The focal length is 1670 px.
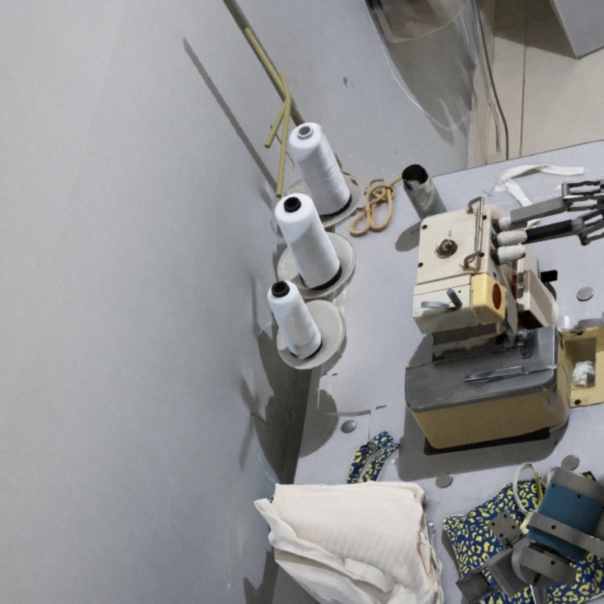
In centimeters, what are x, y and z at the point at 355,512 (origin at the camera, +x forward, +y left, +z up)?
(222.6, -7.1, -28.0)

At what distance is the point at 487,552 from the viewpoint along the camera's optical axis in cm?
219.2

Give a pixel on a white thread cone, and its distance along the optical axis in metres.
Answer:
[325,266], 2.453 metres

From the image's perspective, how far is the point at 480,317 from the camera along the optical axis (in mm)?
2226

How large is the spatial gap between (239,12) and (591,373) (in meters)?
0.729

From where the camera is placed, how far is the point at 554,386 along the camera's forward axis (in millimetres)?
2241

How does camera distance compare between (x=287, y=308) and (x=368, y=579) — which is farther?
(x=287, y=308)

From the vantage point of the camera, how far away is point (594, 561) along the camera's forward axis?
2.112 metres

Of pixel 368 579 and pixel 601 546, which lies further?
pixel 368 579

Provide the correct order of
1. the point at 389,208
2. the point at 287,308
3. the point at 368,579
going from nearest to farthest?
the point at 368,579
the point at 287,308
the point at 389,208

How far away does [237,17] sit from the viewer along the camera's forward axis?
8.044 ft

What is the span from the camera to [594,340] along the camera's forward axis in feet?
7.790

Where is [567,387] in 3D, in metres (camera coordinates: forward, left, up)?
(2.303, -0.365, -0.117)

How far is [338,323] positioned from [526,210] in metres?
0.327

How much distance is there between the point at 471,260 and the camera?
2.273 m

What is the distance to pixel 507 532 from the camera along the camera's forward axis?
183.7 centimetres

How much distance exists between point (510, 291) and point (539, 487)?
30.1cm

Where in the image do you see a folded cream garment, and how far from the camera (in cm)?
(345, 562), 218.7 cm

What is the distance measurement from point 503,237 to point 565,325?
191mm
